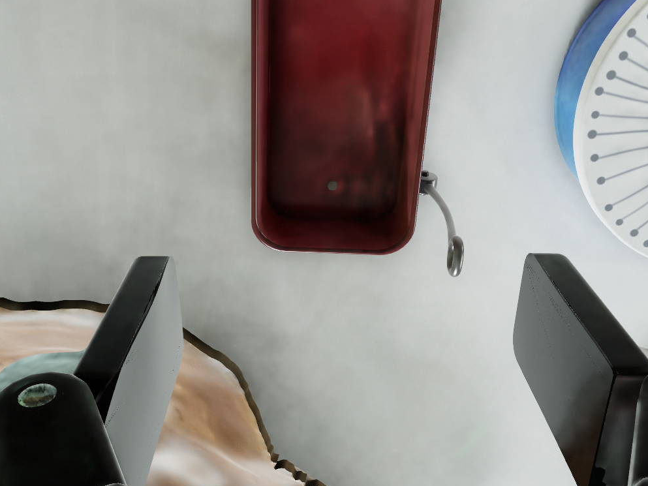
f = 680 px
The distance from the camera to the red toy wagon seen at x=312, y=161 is 21.2 centimetres.
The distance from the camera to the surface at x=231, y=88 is 22.6 centimetres.
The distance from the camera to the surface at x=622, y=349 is 9.3 centimetres.
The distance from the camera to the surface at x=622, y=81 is 19.5 centimetres.
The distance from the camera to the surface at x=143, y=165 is 23.8 centimetres.
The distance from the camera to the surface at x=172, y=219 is 24.8 centimetres.
